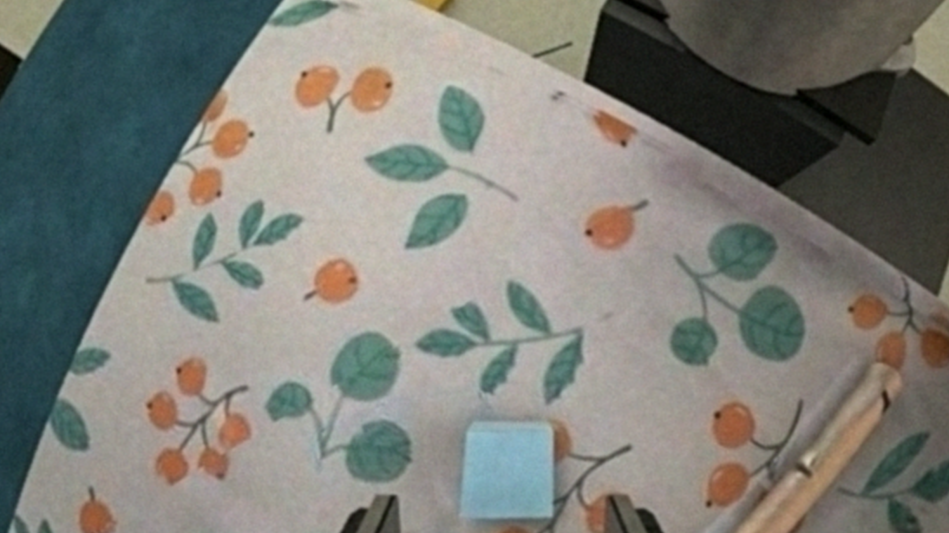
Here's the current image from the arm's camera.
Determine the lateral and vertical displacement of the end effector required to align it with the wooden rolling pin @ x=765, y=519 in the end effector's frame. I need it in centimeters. Right: 11.3 cm and down: 2.9 cm.
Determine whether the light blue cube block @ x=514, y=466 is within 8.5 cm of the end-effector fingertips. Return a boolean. True
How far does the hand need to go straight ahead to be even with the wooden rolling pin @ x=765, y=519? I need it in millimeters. About 44 mm.
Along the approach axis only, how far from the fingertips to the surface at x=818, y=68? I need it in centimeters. About 8.1 cm.
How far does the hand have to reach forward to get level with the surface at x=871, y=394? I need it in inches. About 2.1 in.
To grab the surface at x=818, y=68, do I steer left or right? Right.
